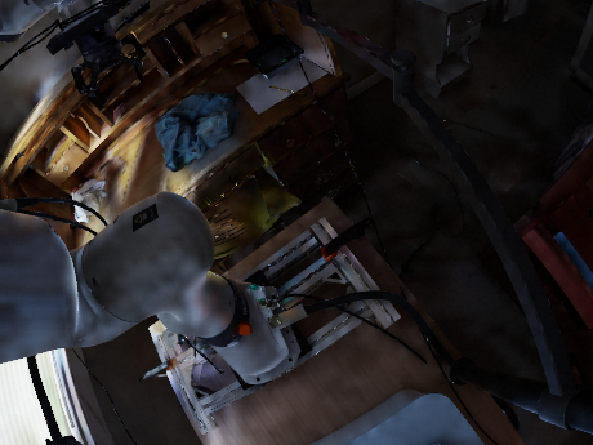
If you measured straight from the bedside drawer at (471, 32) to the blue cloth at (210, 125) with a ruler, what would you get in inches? 65.0
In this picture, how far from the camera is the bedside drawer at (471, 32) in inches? 46.7
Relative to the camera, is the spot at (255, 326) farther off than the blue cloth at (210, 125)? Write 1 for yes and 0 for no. 0
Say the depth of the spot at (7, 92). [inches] 22.7
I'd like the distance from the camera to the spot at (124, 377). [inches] 32.5
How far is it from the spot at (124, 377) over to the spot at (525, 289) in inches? 47.9
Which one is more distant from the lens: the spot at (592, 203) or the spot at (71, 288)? spot at (592, 203)
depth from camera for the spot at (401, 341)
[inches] 19.1
